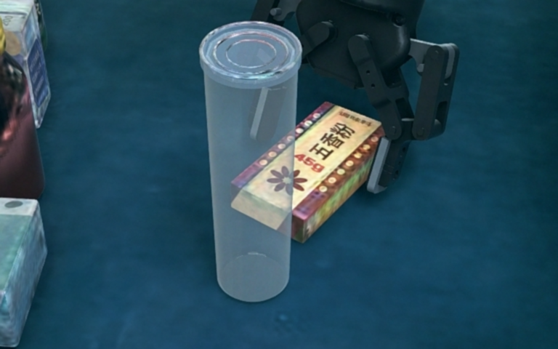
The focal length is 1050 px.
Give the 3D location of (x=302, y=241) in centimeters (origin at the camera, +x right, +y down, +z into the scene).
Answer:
(1.5, 4.2, 66.1)

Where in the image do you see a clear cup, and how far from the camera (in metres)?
(243, 163), 0.551 metres

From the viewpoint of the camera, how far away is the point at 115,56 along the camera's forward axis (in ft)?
2.705

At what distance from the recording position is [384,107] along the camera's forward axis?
0.655m

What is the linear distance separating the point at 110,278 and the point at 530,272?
258 mm

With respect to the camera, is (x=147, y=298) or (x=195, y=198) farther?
(x=195, y=198)

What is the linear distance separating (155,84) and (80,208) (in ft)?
0.476

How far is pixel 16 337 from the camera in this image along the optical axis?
591 millimetres

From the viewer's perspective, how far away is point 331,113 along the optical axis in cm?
73.2

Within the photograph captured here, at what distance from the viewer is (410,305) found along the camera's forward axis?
0.625 metres

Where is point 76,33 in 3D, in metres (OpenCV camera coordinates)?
(-0.164, -0.114, 0.849)

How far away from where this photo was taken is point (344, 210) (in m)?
0.689

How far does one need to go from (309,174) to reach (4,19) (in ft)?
0.761

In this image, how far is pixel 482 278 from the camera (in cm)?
64.2

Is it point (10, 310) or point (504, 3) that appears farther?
point (504, 3)

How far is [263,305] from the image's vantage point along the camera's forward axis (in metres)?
0.624

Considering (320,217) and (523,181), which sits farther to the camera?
(523,181)

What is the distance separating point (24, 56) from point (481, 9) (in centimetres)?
38.8
